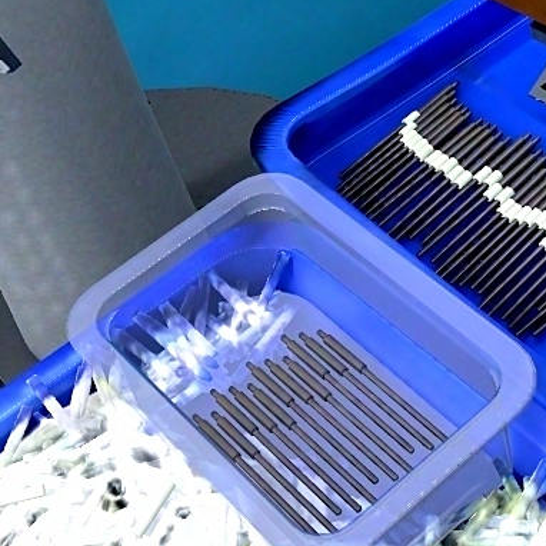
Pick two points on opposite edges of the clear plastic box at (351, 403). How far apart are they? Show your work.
Actual size ≈ 17.6 cm
Endpoints: (178, 225), (464, 519)
Size in pixels = sqrt((464 - 178)^2 + (519 - 225)^2) = 410 px
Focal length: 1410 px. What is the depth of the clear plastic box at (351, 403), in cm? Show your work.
Distance = focal length * actual size / size in pixels = 1410 * 17.6 / 410 = 60.5 cm
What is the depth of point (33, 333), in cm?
119.1
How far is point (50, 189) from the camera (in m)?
1.059
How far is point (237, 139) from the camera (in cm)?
140.7
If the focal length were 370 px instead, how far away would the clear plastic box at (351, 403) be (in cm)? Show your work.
Distance = focal length * actual size / size in pixels = 370 * 17.6 / 410 = 15.9 cm
